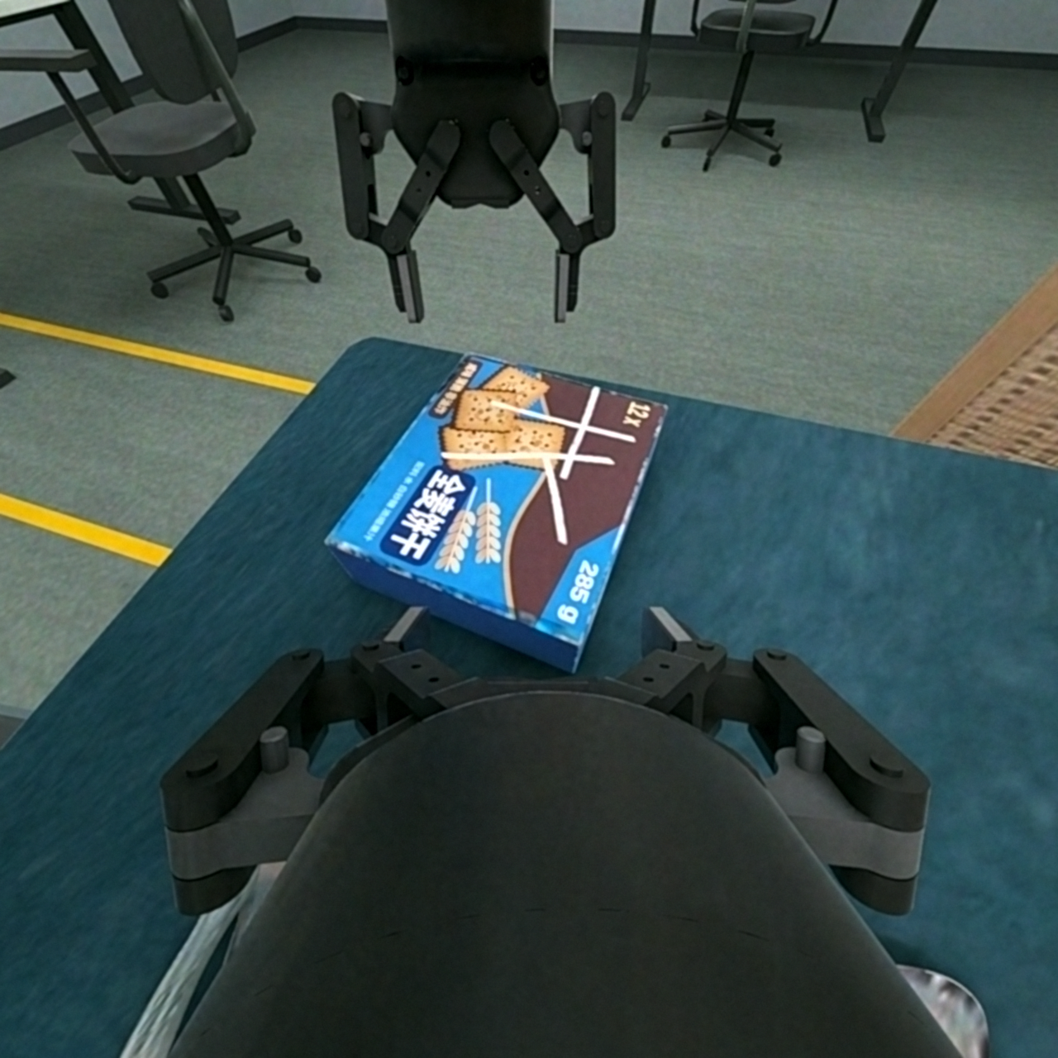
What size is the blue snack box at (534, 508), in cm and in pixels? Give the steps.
Actual size ≈ 14.2 cm
Edge pixels: (388, 456), (622, 540)
Apparent size = √((622 − 388)² + (540 − 456)²) = 249 px
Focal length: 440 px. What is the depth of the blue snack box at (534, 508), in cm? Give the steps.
Depth = focal length × actual size / apparent size = 440 × 14.2 / 249 = 25.1 cm
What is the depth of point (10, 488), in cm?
125.0
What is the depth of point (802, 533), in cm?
28.5
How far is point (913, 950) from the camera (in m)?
0.179
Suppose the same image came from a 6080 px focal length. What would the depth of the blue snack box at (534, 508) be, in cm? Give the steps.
Depth = focal length × actual size / apparent size = 6080 × 14.2 / 249 = 346.7 cm
